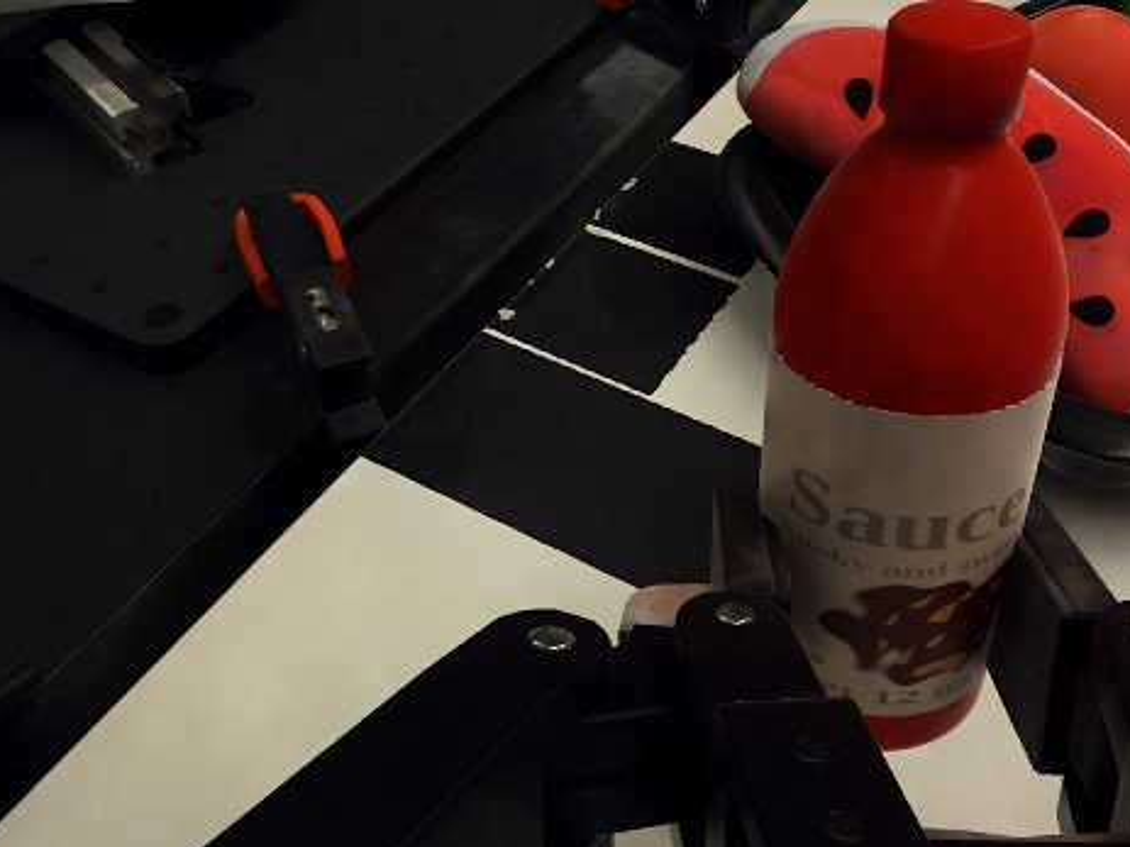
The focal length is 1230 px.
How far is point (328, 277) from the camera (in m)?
0.327
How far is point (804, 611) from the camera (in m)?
0.154
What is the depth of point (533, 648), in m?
0.120
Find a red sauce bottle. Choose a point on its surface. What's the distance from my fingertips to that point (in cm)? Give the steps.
Where the fingertips would meet: at (873, 534), depth: about 17.1 cm
Red sauce bottle: at (867, 362), depth: about 13.0 cm
Ahead = object depth - fingertip depth = 13.0 - 17.1 = -4.1 cm
Right of the fingertips: about -0.9 cm
Down from the fingertips: about -2.1 cm
Distance = sqrt(ahead^2 + right^2 + down^2) = sqrt((-4.1)^2 + (-0.9)^2 + (-2.1)^2) = 4.7 cm
